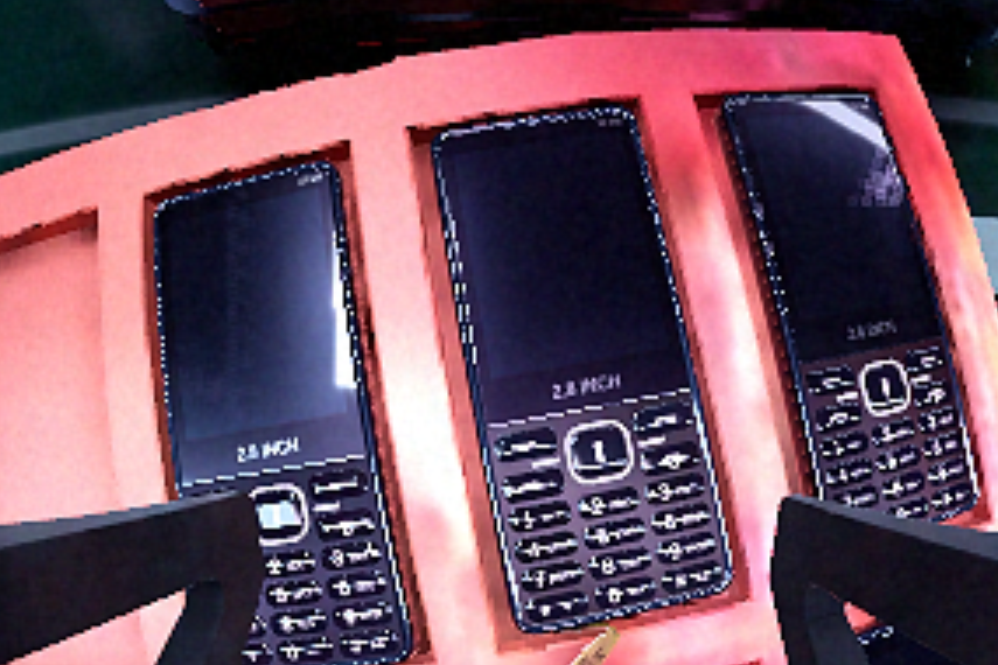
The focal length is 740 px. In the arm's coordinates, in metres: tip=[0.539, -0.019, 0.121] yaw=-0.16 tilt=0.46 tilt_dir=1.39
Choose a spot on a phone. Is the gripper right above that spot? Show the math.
Phone: pixel (313, 463)
Spot straight below the gripper: (522, 514)
Error right in the picture ≈ -0.050 m
Error up in the picture ≈ 0.010 m
Picture right, in the arm's axes = (cos(yaw), sin(yaw)) = (cos(-0.16), sin(-0.16)) = (0.987, -0.159)
Picture up, in the arm's axes = (-sin(yaw), cos(yaw)) = (0.159, 0.987)
Move = error right · picture right + error up · picture up = -0.050 · (0.987, -0.159) + 0.010 · (0.159, 0.987) = (-0.048, 0.018) m
Target = tip + move = (0.539, -0.019) + (-0.048, 0.018) = (0.491, -0.001) m
Length of the move = √((-0.048)² + 0.018²) = 0.051 m
Lined up (within 0.02 m)? 0.051 ≥ 0.02, so no
